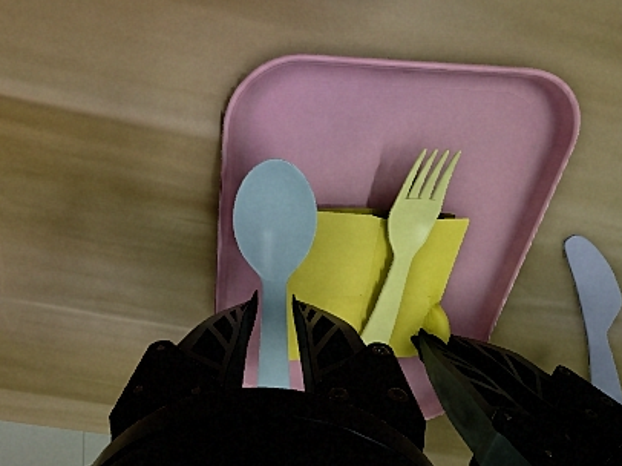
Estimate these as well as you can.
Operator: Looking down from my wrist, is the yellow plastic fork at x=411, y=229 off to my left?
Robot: No
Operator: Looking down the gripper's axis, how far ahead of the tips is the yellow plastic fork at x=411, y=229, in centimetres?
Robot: 2.6 cm in the pointing direction.
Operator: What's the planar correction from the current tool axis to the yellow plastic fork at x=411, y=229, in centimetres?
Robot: Go 7.0 cm right and 2.5 cm up.
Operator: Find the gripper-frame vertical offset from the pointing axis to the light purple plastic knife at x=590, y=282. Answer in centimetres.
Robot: You'd move 1.9 cm down.
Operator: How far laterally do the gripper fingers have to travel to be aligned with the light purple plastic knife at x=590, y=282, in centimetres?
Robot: From here, 19.5 cm right.
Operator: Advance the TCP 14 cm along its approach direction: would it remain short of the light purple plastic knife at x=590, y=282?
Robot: No
